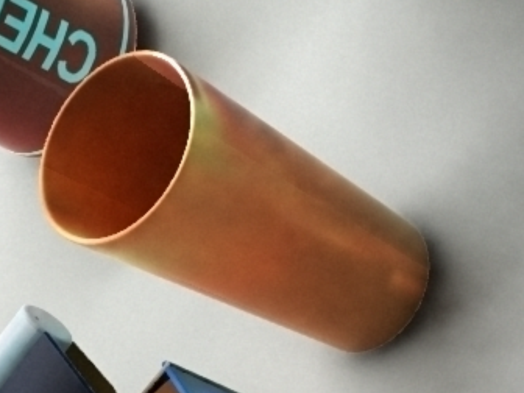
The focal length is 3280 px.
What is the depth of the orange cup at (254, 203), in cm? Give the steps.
Actual size ~ 11.8 cm
Endpoints: (53, 121), (428, 274)
Apparent size = sqrt((428 - 53)**2 + (274 - 121)**2) = 405 px
Distance = focal length * actual size / apparent size = 3280 * 11.8 / 405 = 95.6 cm
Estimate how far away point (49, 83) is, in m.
1.025
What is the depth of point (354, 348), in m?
0.929
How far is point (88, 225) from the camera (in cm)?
88.5
